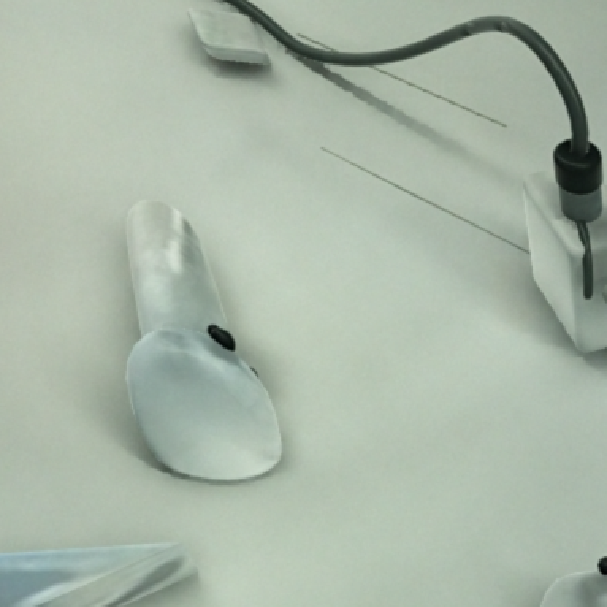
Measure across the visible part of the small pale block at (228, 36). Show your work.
True size ≈ 2.5 cm
Edge pixels: (226, 60), (231, 12)
Apparent size = sqrt((231 - 226)^2 + (60 - 12)^2) = 48 px
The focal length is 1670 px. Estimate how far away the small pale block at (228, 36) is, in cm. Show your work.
Distance = focal length * true size / apparent size = 1670 * 2.5 / 48 = 87.0 cm
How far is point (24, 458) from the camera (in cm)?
70.2
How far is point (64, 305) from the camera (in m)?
0.758
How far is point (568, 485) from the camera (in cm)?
67.0
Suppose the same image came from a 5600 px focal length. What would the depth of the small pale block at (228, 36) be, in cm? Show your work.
Distance = focal length * true size / apparent size = 5600 * 2.5 / 48 = 291.7 cm
